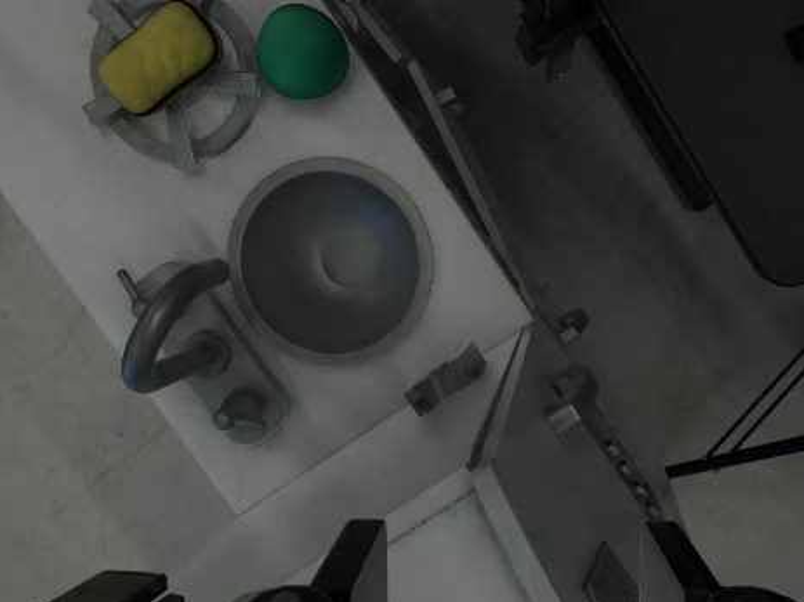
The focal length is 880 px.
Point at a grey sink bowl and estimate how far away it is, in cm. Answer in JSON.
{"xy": [290, 254], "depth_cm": 74.9}
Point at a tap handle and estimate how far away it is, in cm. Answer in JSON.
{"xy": [245, 405], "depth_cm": 68.6}
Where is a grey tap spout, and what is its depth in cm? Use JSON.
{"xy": [209, 271], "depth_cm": 58.4}
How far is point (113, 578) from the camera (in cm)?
11.5
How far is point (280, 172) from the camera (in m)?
0.686
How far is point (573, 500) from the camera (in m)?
0.418
